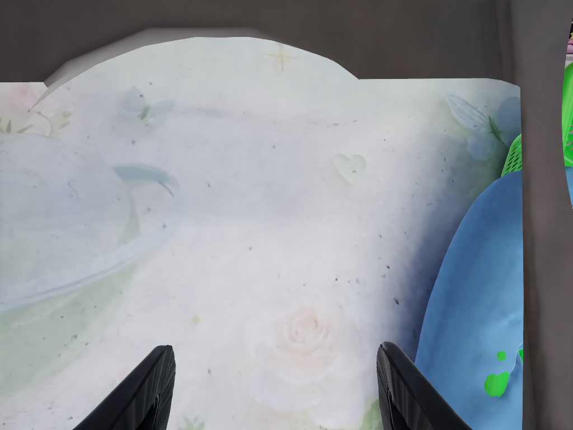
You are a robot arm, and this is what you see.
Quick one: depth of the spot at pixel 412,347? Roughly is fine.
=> 11 inches.
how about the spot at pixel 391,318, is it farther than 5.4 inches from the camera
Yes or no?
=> Yes.
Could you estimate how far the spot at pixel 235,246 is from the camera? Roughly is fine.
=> 11 inches.
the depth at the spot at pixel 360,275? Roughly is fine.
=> 11 inches.
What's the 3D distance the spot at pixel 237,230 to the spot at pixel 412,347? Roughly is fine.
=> 7 inches.
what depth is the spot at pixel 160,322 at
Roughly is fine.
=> 10 inches.
